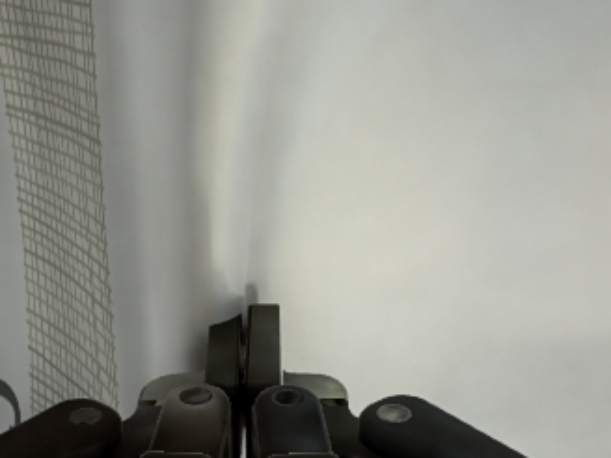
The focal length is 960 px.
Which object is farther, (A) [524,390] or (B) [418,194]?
(A) [524,390]

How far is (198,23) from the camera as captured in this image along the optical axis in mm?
179

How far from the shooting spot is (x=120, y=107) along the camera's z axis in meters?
0.22

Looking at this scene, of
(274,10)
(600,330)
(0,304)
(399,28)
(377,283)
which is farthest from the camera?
(0,304)

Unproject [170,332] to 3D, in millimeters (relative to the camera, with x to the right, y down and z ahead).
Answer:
(-29, 22, 204)

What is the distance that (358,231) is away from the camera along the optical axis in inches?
8.75

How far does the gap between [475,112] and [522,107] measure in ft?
0.05

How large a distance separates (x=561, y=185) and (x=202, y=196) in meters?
0.10

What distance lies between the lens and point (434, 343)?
248 millimetres

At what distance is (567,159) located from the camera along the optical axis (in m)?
0.25

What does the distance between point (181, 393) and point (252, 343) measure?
2.6cm

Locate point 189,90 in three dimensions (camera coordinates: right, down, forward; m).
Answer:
(-0.022, -0.026, 0.183)

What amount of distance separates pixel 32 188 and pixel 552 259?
156 mm

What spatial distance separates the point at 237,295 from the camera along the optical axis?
0.20m

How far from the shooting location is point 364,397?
0.24 metres

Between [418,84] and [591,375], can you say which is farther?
[591,375]

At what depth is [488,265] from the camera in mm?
244

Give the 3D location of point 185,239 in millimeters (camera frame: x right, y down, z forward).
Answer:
(-24, 2, 192)

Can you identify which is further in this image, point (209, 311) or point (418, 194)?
point (418, 194)

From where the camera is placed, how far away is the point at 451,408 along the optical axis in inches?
10.53

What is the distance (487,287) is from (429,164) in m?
0.04

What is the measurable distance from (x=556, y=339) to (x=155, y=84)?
0.14m

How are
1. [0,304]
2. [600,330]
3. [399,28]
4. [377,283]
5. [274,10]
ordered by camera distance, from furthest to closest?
[0,304] → [600,330] → [377,283] → [399,28] → [274,10]
